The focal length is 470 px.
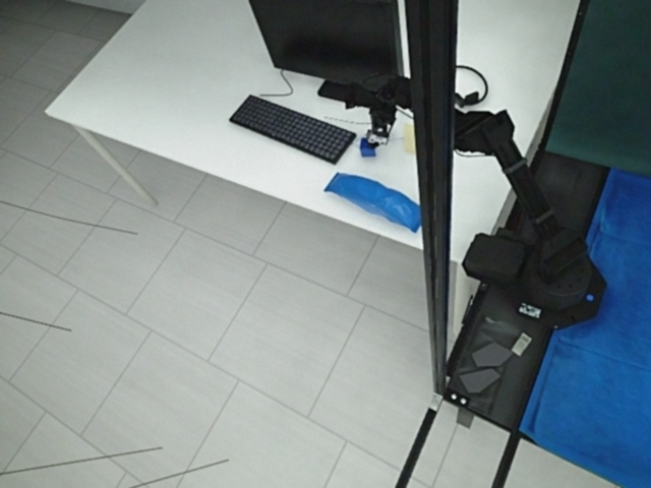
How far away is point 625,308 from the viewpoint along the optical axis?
1.044 metres

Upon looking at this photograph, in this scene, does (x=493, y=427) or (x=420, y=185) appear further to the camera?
(x=493, y=427)

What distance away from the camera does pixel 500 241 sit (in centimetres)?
108.3

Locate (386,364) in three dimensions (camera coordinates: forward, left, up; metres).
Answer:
(1.830, -0.234, -0.466)

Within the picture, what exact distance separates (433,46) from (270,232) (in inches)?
79.83

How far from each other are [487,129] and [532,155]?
4.497ft

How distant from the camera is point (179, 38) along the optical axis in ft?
6.233

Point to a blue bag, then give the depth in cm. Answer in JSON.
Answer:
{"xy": [364, 190], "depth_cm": 124.7}

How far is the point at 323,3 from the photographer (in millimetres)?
1263

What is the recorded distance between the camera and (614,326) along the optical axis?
1.031 meters

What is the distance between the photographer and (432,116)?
27.8 centimetres

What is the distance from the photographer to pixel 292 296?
2.053 m

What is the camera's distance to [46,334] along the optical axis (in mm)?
2232

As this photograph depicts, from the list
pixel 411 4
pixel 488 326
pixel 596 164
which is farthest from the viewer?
pixel 596 164

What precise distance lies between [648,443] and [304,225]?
5.114 feet

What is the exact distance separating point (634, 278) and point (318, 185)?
82.9cm

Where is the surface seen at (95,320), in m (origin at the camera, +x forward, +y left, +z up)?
(2.211, 1.076, -0.359)

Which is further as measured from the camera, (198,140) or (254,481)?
(254,481)

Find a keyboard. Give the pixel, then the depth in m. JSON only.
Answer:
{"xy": [333, 144], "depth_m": 1.434}
